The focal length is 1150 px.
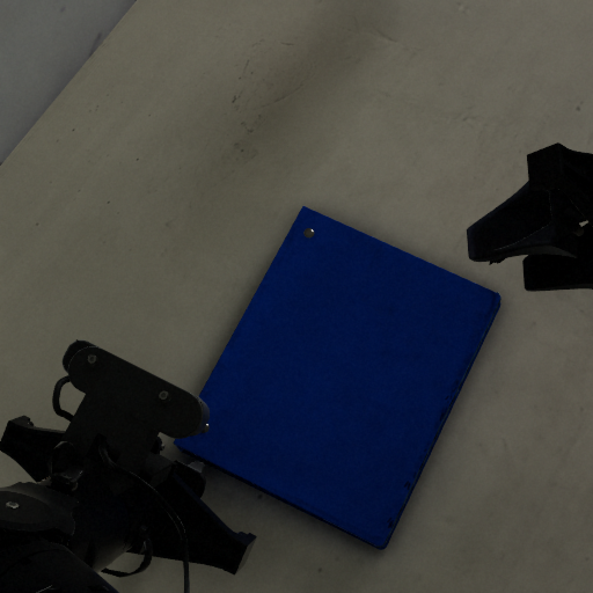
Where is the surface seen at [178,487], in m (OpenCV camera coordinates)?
(-0.068, 0.111, 0.665)

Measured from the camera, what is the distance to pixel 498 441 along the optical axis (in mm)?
753

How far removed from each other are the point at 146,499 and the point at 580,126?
41.9 cm

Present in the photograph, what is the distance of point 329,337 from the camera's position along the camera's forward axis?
77.0cm

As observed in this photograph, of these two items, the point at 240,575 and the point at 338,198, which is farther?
the point at 338,198

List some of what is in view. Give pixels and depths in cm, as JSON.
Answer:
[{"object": "blue binder", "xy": [361, 363], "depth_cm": 76.3}]

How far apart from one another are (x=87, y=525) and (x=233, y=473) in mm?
181

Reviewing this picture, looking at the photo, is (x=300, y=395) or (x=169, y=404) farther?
(x=300, y=395)

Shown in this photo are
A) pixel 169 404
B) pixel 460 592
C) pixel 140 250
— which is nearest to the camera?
pixel 169 404

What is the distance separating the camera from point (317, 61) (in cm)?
87.0

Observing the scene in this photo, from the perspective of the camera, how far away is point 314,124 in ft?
2.792

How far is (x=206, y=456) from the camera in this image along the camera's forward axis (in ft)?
2.444

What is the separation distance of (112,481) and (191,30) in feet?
1.353

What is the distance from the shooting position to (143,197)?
842 mm

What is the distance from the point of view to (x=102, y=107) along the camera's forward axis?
2.863 feet

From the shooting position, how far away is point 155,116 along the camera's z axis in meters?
0.866

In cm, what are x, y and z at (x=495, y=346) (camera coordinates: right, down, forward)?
(13.4, 3.4, 77.6)

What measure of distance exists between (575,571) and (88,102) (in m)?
0.488
